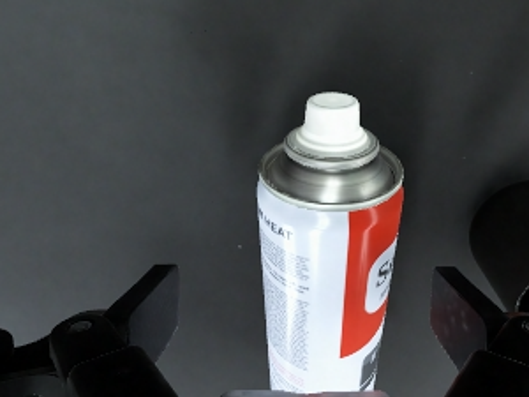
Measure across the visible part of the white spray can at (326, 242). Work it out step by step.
Actual size ≈ 4.7 cm
Endpoints: (261, 242), (396, 242)
Size in the image = 396 - 261 = 135 px
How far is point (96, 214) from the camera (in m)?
0.17
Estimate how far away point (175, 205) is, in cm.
17.3
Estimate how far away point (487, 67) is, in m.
0.15
